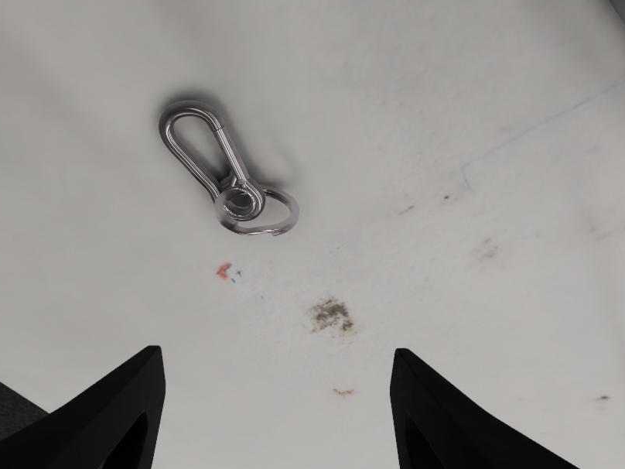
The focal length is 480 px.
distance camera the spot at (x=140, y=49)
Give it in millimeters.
149 millimeters
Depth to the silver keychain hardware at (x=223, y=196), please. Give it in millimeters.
167 millimeters
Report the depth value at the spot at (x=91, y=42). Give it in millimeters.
147 millimeters
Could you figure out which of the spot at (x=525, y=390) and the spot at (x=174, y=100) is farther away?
the spot at (x=525, y=390)
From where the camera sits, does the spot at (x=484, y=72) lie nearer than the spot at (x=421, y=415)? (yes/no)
no
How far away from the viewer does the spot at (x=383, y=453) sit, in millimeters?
285 millimeters
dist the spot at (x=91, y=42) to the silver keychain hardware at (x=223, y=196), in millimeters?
63 millimeters
